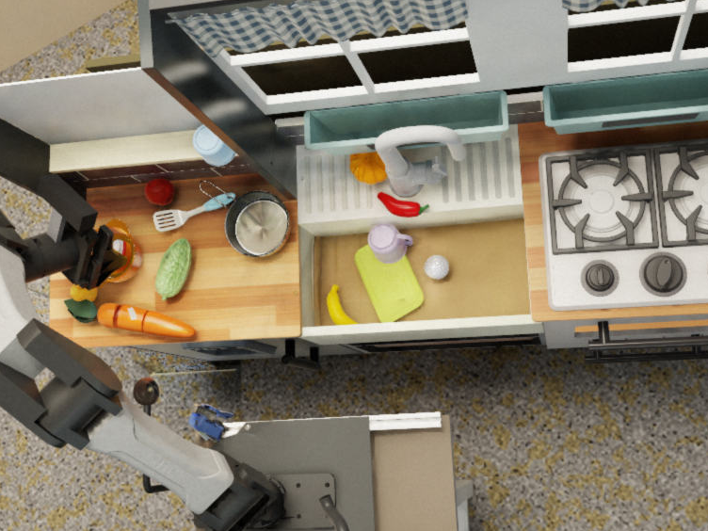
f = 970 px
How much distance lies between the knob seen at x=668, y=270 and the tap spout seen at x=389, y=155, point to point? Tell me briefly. 1.3 feet or so.
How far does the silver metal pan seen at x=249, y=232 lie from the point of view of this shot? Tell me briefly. Roughly 4.6 feet from the viewpoint.
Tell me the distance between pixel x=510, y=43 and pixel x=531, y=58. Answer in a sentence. That's roughly 0.2 feet.
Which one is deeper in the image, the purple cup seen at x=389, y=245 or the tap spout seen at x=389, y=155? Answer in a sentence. The purple cup is more distant.
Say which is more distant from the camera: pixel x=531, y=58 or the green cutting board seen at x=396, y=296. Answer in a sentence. The green cutting board seen at x=396, y=296 sits farther back.
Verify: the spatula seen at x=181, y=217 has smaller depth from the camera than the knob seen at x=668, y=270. no
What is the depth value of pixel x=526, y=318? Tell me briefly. About 4.3 feet from the camera.
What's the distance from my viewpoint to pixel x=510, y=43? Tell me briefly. 3.5 feet or so.
